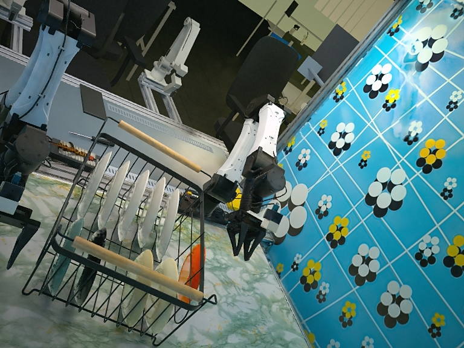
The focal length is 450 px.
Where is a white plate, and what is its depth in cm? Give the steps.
Location: (167, 229)
Endpoints: (158, 257), (175, 190)
Span in the image = √((175 - 158)² + (257 - 190)²) = 69 px
Actual span ≈ 16.7 cm
Distance from the camera = focal length × actual span / span in the image = 450 × 16.7 / 69 = 108.9 cm
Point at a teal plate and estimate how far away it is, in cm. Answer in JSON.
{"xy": [57, 278], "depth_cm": 77.9}
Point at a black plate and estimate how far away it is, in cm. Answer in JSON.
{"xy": [81, 296], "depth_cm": 80.5}
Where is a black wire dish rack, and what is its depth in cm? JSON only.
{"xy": [89, 245], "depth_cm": 72.4}
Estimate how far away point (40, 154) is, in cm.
77.6
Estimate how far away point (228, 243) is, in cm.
138.4
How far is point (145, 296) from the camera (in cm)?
82.6
